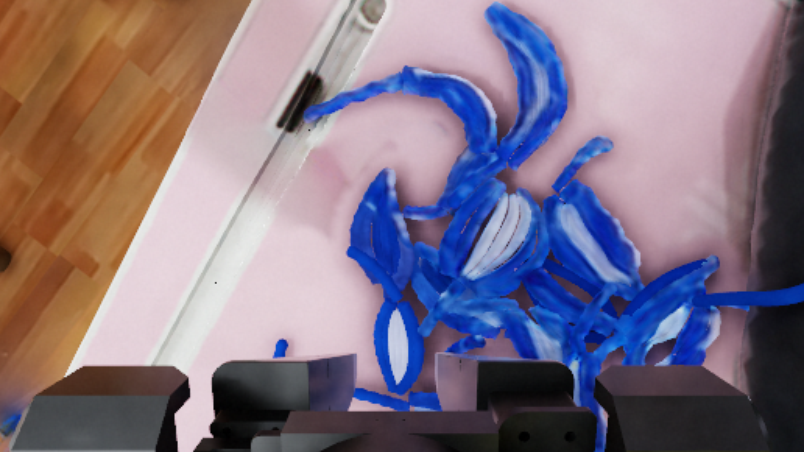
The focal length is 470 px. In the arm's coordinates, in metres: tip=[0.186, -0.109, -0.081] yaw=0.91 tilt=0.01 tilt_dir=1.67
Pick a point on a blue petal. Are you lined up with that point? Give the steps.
Blue petal: at (396, 323)
Spot straight below the gripper: (396, 346)
Gap right in the image ≈ 0.000 m
Gap up in the image ≈ 0.013 m
Image right, in the arm's axes = (cos(yaw), sin(yaw)) = (cos(0.91), sin(0.91)) = (0.614, 0.790)
Image up, in the arm's axes = (-sin(yaw), cos(yaw)) = (-0.790, 0.614)
Move = gap right × image right + gap up × image up = 0.000 × (0.614, 0.790) + 0.013 × (-0.790, 0.614) = (-0.010, 0.008) m
Target = tip + move = (0.186, -0.109) + (-0.010, 0.008) = (0.176, -0.101) m
Distance to move = √((-0.010)² + 0.008²) = 0.013 m
Lined up (within 0.02 m)? 0.013 < 0.02, so yes
